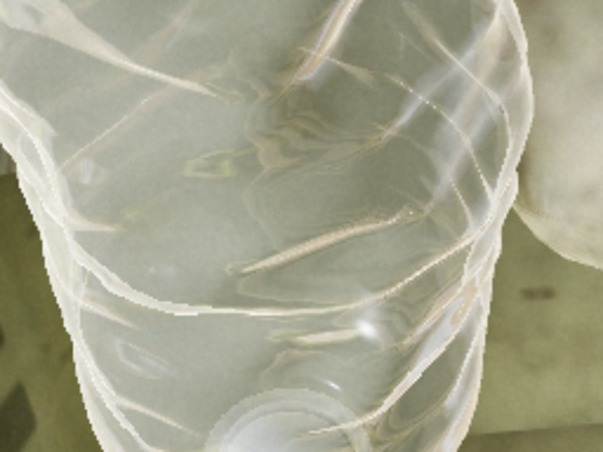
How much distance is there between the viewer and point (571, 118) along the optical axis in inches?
9.90

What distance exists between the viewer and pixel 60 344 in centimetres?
33.6

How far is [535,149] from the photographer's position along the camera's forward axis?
258 mm

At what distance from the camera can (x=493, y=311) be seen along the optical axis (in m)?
0.333

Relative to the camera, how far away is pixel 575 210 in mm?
256

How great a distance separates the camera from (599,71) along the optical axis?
0.806ft

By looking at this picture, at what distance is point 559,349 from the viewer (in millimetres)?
335

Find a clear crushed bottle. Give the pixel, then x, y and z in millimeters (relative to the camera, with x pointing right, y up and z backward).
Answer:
[194, 52], at (-12, 19, -187)

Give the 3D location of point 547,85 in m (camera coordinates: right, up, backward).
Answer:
(0.037, 0.021, -0.251)

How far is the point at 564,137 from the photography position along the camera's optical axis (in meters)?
0.253
